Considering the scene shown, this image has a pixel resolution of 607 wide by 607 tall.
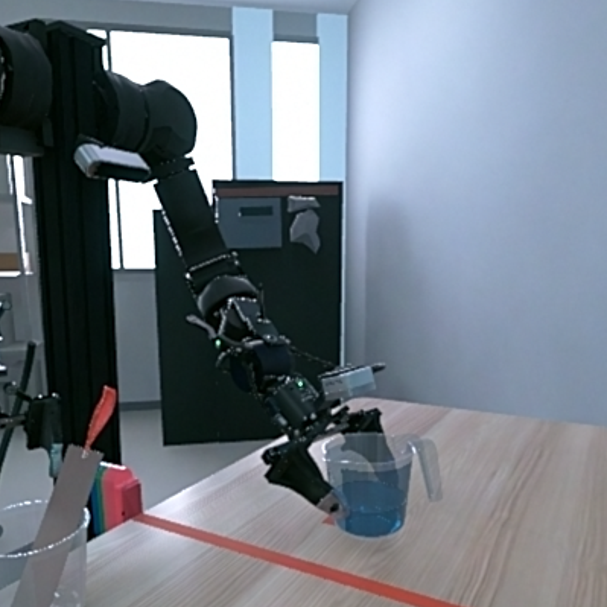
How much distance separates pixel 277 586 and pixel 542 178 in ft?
5.409

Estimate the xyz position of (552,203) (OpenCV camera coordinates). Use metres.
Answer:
(0.744, -0.292, 1.776)

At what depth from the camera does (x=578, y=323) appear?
165.0 centimetres

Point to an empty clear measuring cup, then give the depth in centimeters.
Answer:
[38, 606], 41.5 centimeters

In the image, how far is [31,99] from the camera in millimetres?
580

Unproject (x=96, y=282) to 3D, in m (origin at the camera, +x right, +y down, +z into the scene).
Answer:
(-0.242, -0.023, 0.671)

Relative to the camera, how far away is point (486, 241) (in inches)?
84.56

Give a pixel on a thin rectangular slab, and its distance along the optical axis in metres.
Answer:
(67, 483), 0.486 metres

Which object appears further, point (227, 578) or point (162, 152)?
point (162, 152)

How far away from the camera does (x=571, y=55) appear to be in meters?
1.713

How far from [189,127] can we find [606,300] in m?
1.245

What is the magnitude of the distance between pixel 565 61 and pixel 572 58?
0.108ft

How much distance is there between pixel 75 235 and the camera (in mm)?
644

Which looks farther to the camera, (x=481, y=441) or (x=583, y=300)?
(x=583, y=300)

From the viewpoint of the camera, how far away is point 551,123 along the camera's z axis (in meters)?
1.792

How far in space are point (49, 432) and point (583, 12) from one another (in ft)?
5.758

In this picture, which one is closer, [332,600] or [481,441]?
[332,600]

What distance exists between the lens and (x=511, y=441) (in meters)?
0.927

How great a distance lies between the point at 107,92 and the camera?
0.674 metres

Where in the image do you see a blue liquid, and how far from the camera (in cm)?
[375,478], 52.9 cm
